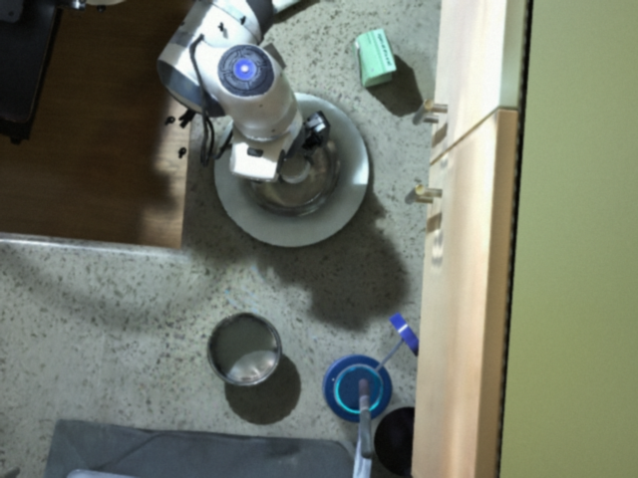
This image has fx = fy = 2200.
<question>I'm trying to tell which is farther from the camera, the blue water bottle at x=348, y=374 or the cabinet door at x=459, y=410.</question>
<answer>The blue water bottle</answer>
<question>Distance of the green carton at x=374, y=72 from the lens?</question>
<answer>3.10 metres</answer>
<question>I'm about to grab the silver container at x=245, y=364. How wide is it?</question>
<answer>0.11 metres</answer>
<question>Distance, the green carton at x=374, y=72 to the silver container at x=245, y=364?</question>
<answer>0.46 metres</answer>
